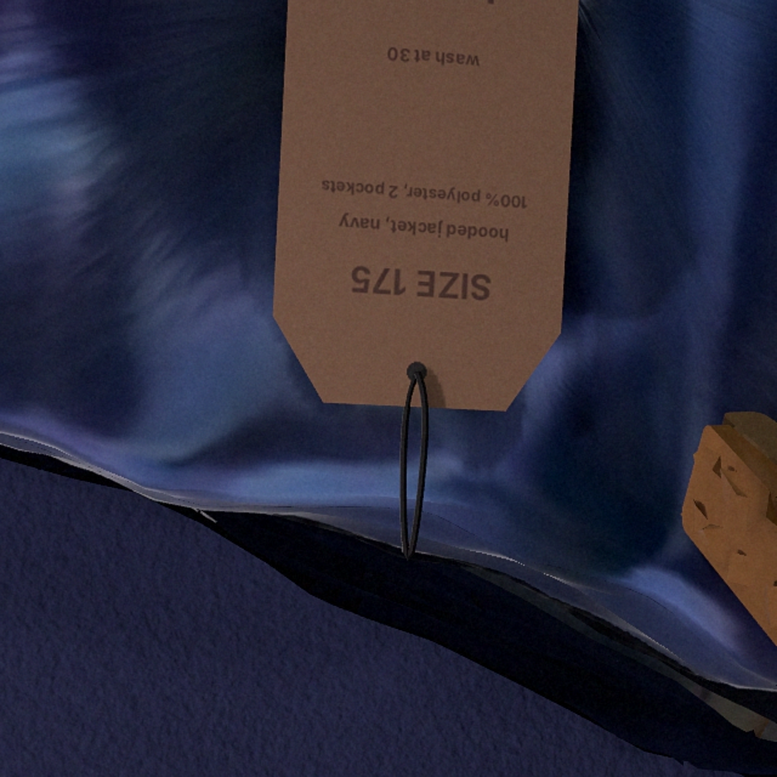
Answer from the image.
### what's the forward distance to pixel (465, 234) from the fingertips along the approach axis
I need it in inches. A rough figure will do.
Around 3 in to go.

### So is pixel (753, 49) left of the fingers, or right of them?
Right, as far as I can tell.

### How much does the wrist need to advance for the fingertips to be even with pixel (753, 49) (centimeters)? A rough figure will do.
12 cm along the approach axis.

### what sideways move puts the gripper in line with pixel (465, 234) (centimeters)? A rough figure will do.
Best guess: 3 cm right.

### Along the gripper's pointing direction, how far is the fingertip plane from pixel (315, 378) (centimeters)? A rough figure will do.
Pixel (315, 378) is 7 cm ahead.

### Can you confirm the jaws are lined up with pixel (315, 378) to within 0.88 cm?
no

